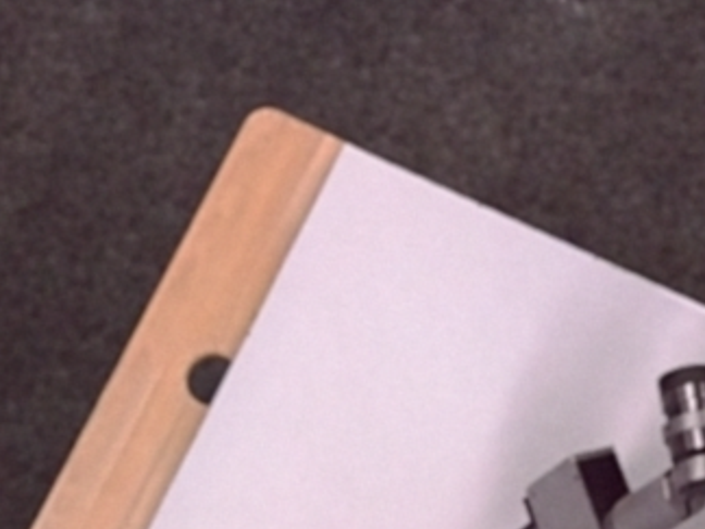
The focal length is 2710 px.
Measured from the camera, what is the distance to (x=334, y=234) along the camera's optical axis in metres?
2.456

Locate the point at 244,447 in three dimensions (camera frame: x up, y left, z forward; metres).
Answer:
(-0.163, 0.096, 2.417)

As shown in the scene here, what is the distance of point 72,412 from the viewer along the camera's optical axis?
3.090m

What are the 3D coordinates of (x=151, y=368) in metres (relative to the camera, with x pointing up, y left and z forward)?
(-0.095, 0.182, 2.457)

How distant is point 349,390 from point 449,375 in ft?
0.297

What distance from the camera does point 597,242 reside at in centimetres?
310.0

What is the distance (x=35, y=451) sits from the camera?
3.082 m

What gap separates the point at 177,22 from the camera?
318.8 centimetres

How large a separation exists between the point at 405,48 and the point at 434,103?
0.242 feet

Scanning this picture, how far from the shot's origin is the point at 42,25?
3197 millimetres

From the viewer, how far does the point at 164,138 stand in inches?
124.31

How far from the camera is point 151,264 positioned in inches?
123.00

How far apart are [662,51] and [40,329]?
786mm

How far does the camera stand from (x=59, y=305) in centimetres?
311.9

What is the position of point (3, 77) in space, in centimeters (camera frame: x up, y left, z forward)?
(21.8, 40.7, 318.5)
